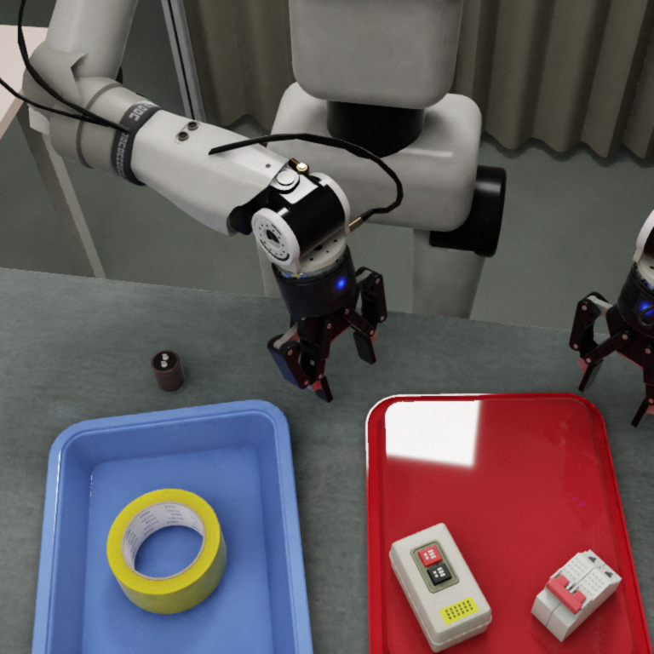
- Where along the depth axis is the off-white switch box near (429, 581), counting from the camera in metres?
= 0.796
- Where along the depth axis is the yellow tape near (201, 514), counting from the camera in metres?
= 0.870
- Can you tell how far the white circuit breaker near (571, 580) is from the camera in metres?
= 0.782
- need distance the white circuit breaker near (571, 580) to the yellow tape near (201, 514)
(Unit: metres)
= 0.352
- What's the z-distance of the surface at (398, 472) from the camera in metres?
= 0.921
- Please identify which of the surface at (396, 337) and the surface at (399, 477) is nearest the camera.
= surface at (399, 477)
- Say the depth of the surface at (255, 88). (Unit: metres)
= 2.341
